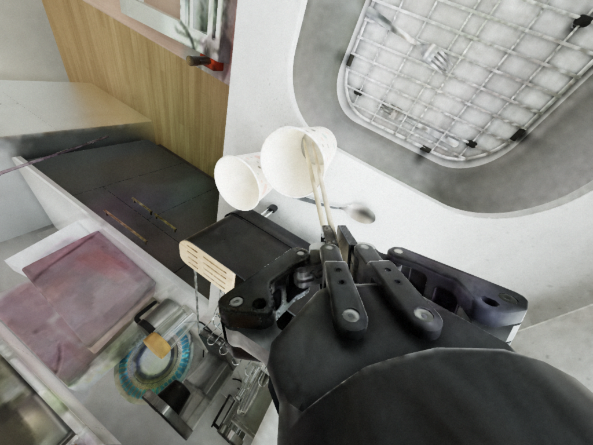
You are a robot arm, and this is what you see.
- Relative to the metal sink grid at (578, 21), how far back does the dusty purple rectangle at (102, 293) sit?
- 26.1 in.
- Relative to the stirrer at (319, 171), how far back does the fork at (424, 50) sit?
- 5.3 in.
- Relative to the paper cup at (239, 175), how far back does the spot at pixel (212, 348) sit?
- 28.4 in.
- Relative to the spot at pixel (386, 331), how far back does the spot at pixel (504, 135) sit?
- 12.8 in.
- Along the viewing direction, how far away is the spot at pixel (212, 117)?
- 60.0 in.
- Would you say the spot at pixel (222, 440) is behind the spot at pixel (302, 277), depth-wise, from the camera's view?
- Yes.
